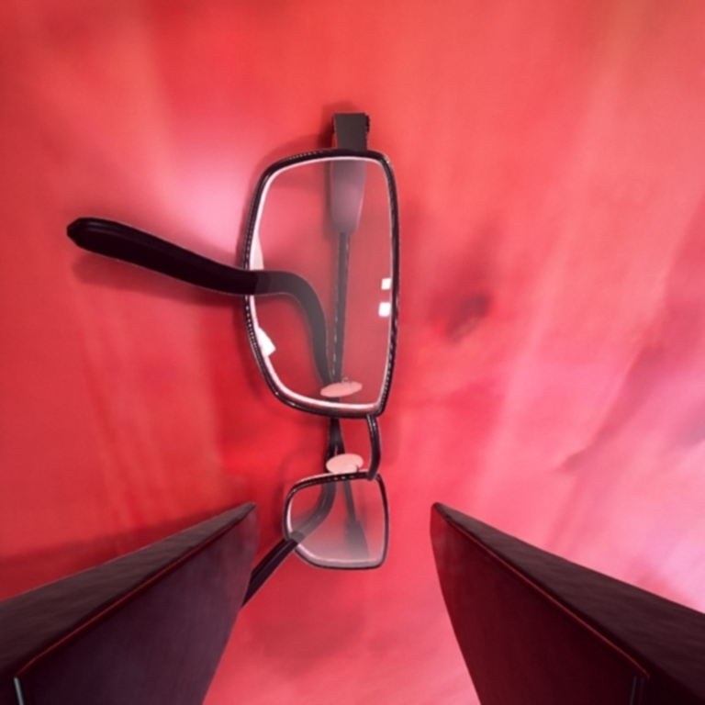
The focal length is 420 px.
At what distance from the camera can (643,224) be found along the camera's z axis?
0.370ft

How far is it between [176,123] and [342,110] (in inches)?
1.06

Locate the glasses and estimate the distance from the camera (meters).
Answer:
(313, 344), 0.078 meters

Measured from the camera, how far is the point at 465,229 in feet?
0.301

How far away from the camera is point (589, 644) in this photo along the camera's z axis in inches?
1.78

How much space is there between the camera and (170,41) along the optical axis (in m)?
0.058

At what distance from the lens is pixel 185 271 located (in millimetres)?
65

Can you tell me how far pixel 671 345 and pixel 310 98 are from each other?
0.503 feet

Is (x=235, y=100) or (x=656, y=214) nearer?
(x=235, y=100)

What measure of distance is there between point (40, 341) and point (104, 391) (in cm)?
1.4

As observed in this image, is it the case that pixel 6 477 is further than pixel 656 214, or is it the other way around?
pixel 656 214

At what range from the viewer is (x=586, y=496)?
188mm

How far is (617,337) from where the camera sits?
0.443 feet

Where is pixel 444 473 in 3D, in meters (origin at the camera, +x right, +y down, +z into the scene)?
(0.030, 0.040, 0.136)

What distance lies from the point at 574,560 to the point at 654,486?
58mm

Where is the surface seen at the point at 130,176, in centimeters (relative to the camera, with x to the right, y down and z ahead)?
(-3.4, -2.7, 6.4)

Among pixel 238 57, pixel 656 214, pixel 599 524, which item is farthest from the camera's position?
pixel 599 524

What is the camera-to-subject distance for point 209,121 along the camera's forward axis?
0.064 meters
